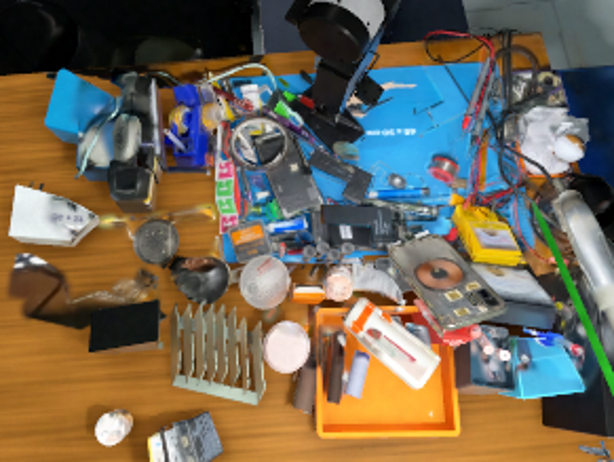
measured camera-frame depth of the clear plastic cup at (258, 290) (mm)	705
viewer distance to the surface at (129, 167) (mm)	700
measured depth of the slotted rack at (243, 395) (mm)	755
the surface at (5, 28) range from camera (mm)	1117
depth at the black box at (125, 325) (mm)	668
